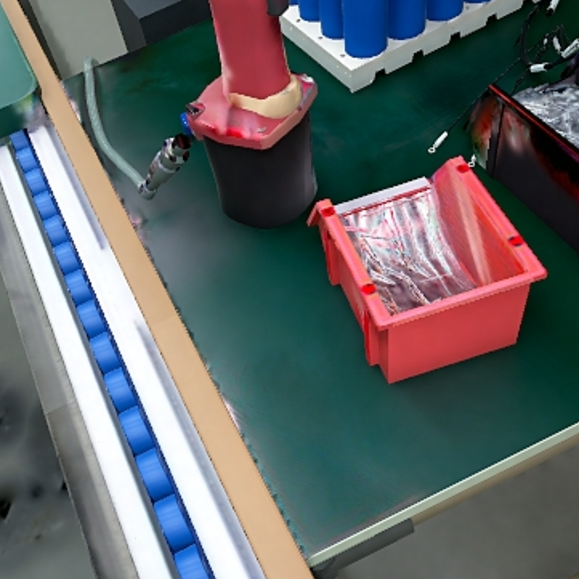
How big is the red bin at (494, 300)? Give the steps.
Physical size ≈ 12.2 cm
Opposite edges: (346, 296), (521, 237)
Apparent size = √((521 − 346)² + (296 − 237)²) = 185 px
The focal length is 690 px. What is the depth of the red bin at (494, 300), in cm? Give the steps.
Depth = focal length × physical size ÷ apparent size = 690 × 12.2 ÷ 185 = 45.5 cm
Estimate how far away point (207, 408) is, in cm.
44.8
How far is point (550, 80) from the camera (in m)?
0.614
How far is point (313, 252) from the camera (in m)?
0.551
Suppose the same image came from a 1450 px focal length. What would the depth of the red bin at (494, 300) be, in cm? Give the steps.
Depth = focal length × physical size ÷ apparent size = 1450 × 12.2 ÷ 185 = 95.6 cm
